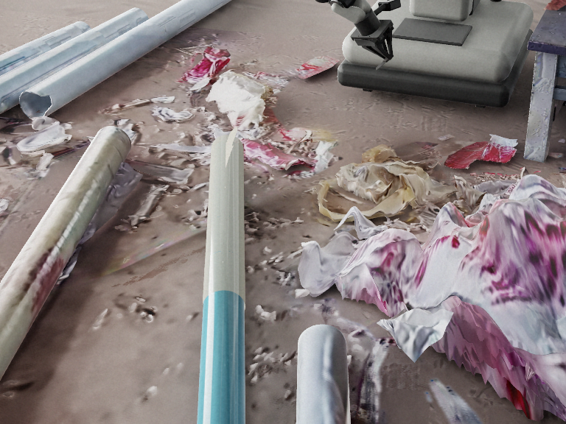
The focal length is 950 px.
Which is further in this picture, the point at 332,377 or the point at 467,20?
the point at 467,20

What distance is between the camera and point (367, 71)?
2.69 meters

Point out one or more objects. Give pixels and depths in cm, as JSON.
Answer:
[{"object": "red scrap", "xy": [497, 152], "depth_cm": 244.6}, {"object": "long tube", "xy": [227, 157], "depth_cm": 225.9}, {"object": "stained beige pipe", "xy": [50, 238], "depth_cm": 198.8}]

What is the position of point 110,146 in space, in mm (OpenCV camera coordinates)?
(-422, -160, 2341)

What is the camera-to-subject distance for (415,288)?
74.49 inches

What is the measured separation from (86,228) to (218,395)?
2.275 ft

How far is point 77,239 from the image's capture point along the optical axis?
2069 mm

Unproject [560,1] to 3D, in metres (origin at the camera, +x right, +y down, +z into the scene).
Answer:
(0.717, -0.545, 2.463)

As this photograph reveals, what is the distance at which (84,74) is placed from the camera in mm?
2741

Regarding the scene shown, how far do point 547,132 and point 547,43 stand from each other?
0.24m

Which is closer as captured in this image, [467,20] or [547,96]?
[547,96]

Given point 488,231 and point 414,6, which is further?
point 414,6

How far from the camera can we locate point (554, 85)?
91.30 inches

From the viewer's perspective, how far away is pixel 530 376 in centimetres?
162.1

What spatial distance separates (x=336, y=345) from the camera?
1696 millimetres

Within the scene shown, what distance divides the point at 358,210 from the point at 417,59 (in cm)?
63.5

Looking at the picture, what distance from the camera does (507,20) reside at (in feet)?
9.04

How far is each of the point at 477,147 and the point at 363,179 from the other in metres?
0.37
